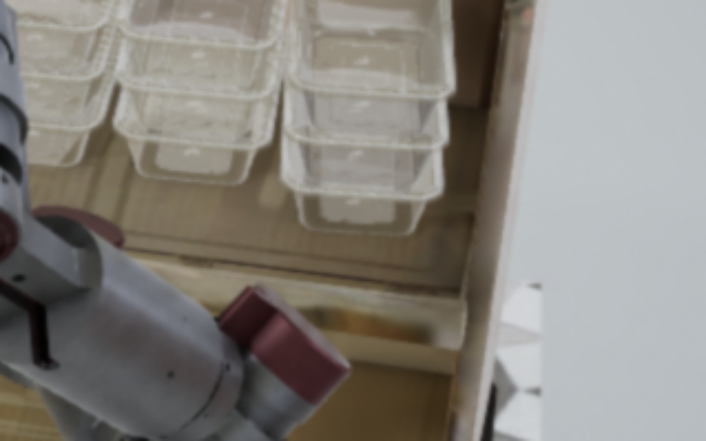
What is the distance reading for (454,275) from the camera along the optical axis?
76.74 inches

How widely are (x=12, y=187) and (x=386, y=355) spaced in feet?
3.242

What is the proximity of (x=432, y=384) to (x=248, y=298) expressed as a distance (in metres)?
0.770

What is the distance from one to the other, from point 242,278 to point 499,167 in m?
0.202

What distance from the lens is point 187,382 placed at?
1469mm

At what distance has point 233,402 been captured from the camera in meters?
1.514

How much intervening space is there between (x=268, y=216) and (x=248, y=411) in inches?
18.40

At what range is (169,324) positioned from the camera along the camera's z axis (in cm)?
144.9

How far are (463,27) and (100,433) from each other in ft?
2.032

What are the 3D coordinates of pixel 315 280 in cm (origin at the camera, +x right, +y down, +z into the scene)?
(-2.6, 4.2, 193.2)

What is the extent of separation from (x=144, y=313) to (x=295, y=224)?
56.6 centimetres

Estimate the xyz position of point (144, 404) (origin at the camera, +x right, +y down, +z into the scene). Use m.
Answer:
(-0.110, 0.097, 1.460)

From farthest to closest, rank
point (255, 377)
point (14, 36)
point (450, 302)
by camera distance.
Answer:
point (450, 302) > point (255, 377) > point (14, 36)

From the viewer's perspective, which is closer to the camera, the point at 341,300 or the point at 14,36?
the point at 14,36

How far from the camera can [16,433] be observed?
2178 millimetres

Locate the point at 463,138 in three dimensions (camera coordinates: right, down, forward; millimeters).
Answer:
(84, -63, 2108)

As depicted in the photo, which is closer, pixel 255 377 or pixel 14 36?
pixel 14 36

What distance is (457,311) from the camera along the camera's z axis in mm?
1918

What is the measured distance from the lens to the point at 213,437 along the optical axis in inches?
60.61

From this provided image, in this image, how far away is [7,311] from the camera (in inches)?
55.36

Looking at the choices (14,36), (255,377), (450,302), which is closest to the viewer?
(14,36)

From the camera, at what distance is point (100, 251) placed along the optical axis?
140.3 cm
